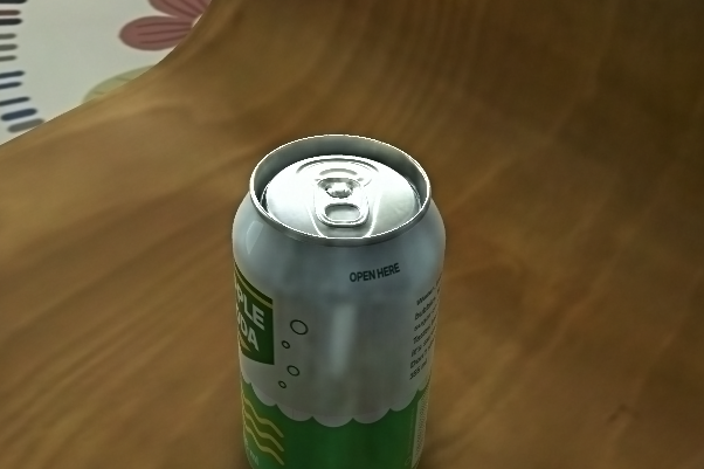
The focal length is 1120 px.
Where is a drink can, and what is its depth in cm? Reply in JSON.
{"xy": [311, 200], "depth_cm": 33.5}
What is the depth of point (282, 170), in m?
0.346
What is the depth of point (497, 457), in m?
0.423
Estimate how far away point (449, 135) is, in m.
0.525
